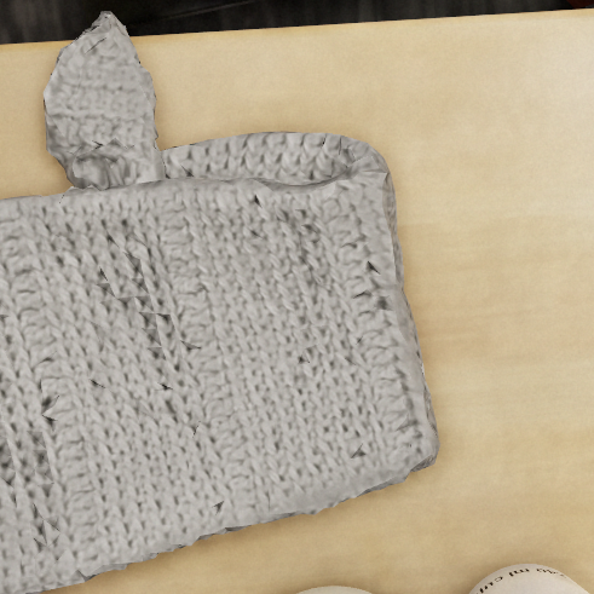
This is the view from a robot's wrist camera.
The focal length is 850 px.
the surface at column 323, row 284 depth (from camera) - 12.3 inches
depth of the surface at column 86, row 10 - 46.6 inches
the surface at column 379, row 364 distance to camera - 12.5 inches
distance camera to the surface at column 380, row 583 - 13.1 inches
the surface at column 260, row 411 distance to camera - 12.4 inches
straight-line distance the surface at column 236, row 145 to the surface at column 323, row 284 - 2.4 inches
